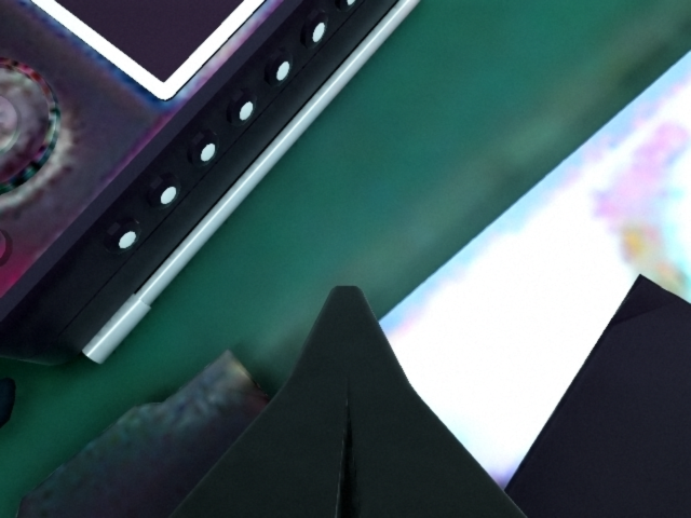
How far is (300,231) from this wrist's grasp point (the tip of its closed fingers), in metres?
0.029

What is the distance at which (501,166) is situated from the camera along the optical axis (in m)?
0.134

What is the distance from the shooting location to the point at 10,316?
3.68 inches

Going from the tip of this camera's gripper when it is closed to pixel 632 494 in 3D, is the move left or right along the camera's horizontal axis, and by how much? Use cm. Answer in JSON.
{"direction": "right", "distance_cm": 4.8}

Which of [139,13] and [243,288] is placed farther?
[243,288]

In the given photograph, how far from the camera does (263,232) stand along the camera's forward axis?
131 millimetres

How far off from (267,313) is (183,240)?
2.4 centimetres

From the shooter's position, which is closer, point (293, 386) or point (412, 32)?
point (293, 386)

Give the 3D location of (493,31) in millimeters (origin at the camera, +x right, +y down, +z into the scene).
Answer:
(34, -52, 142)

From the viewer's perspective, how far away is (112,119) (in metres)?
0.100

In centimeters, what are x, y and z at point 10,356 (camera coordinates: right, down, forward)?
(-5.6, 1.6, 10.4)

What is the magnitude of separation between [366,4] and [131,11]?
4.8cm

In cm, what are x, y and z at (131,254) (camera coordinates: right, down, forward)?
(-3.9, -0.1, 11.2)

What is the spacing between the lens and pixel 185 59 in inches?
4.00

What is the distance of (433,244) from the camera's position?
130 mm

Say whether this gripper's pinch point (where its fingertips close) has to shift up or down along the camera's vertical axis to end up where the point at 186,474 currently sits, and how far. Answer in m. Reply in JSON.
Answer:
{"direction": "down", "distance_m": 0.029}

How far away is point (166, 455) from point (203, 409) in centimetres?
1.0

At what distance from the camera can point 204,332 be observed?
0.412ft

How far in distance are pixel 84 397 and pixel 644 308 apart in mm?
109

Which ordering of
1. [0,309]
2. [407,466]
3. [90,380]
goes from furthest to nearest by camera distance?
[90,380], [0,309], [407,466]

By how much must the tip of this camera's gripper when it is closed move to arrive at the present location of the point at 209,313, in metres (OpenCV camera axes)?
(-0.028, 0.002, 0.019)

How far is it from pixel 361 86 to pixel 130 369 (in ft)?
0.257

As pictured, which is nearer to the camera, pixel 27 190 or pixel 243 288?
pixel 27 190

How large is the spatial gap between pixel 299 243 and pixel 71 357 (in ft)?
0.164

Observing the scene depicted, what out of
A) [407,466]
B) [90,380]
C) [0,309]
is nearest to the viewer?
[407,466]

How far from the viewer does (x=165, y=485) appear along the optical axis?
11.0cm

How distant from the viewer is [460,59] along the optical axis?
14.1cm
